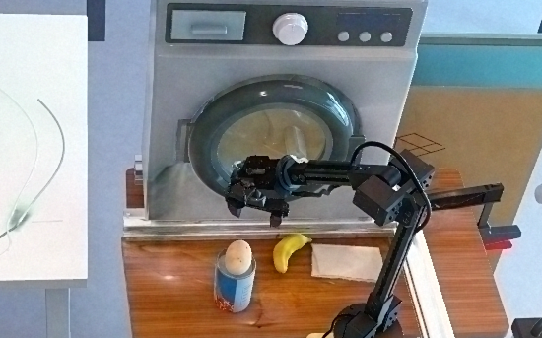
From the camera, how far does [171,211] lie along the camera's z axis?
1.848 meters

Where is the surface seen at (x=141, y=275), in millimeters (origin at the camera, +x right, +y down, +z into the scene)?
(-206, 169, 1830)

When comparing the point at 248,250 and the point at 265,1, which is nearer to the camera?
the point at 265,1

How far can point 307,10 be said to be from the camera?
5.279 ft

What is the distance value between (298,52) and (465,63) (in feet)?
1.768

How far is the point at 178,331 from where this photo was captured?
1761 millimetres

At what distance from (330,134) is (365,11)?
21.3 centimetres

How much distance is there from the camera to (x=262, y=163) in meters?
1.581

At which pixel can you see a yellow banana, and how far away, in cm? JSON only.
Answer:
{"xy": [283, 250], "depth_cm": 186.3}

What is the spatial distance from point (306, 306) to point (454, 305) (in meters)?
0.243

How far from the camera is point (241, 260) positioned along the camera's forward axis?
1736 mm

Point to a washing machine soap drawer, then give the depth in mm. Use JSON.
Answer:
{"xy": [198, 26], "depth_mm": 1595}

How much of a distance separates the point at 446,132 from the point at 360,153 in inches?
14.00

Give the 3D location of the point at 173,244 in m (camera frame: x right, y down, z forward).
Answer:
(-0.159, 0.124, 1.883)

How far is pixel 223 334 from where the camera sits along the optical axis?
5.795ft

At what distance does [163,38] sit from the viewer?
63.73 inches

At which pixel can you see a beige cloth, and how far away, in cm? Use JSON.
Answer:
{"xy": [357, 258], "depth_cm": 190.1}

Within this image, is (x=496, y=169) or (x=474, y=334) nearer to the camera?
(x=474, y=334)

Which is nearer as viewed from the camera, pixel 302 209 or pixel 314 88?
pixel 314 88

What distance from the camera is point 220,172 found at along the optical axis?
177.3cm
